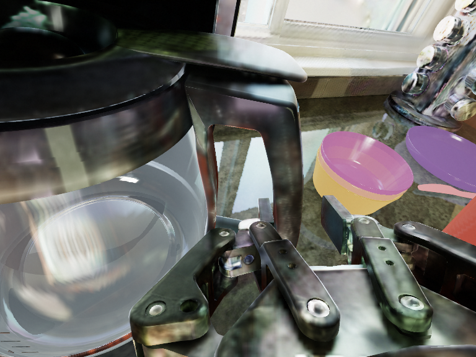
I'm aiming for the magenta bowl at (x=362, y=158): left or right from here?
To center on the magenta bowl at (x=362, y=158), the arm must translate right.
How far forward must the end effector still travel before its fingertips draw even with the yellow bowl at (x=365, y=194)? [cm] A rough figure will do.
The yellow bowl at (x=365, y=194) lies ahead of the gripper tips, along the gripper axis, by 12 cm.
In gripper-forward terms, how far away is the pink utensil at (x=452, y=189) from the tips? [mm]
The gripper's remaining advance to be level with the pink utensil at (x=452, y=189) is 239 mm.
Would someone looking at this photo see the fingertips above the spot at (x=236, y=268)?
Yes.
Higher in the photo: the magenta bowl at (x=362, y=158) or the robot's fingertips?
In the photo, the magenta bowl at (x=362, y=158) appears higher than the robot's fingertips.
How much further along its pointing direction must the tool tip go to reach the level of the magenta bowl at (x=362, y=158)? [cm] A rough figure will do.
Measured along the approach axis, the fingertips are short of the magenta bowl at (x=362, y=158) by 22 cm.
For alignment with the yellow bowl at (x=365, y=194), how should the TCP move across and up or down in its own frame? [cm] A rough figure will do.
To line the gripper up with the yellow bowl at (x=365, y=194) in its own frame, it should move 11 cm to the right and 3 cm down.
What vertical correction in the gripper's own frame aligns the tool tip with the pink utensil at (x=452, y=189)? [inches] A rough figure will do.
The gripper's vertical error to the pink utensil at (x=452, y=189), expressed in its own frame, is 3 in down.
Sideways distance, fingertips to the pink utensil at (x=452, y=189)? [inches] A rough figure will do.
For the fingers to line up with the pink utensil at (x=452, y=189), the hand should shift 12 in to the right.
